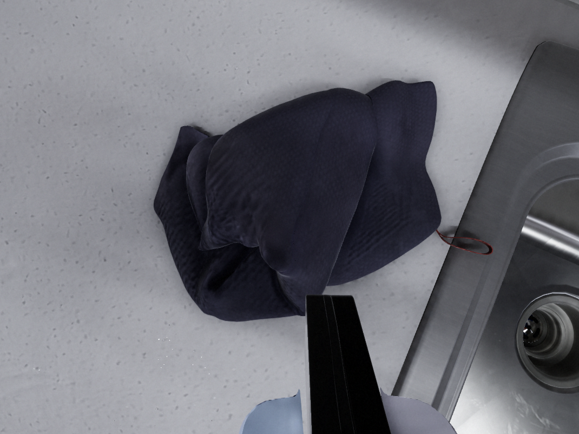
- For the log: distance between the dark cloth located at (330, 162) and pixel (520, 166)?
- About 16.5 centimeters
- For the log: distance between pixel (203, 71) and pixel (236, 340)?
- About 22.0 centimeters
- For the log: distance between pixel (339, 369) and pixel (495, 208)?
- About 23.9 centimeters
- For the log: distance between pixel (251, 84) and pixel (303, 399)?
- About 25.4 centimeters
- Give me the range from the camera to the dark cloth located at (330, 162).
- About 19.2 centimeters
- What depth would a depth sensor at the camera report for pixel (251, 84)?
- About 25.0 centimeters
- Tell me how far into the scene pixel (520, 166) sits, measured from the camera.
- About 23.9 centimeters
- depth of pixel (236, 340)
- About 24.1 centimeters
